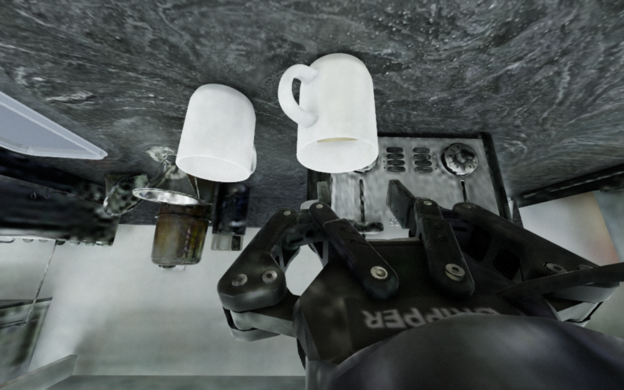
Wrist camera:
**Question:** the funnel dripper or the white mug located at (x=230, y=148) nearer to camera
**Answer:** The white mug.

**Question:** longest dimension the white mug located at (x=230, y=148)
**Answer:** Around 0.115m.

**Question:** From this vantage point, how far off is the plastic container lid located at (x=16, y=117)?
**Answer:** Around 0.298m.

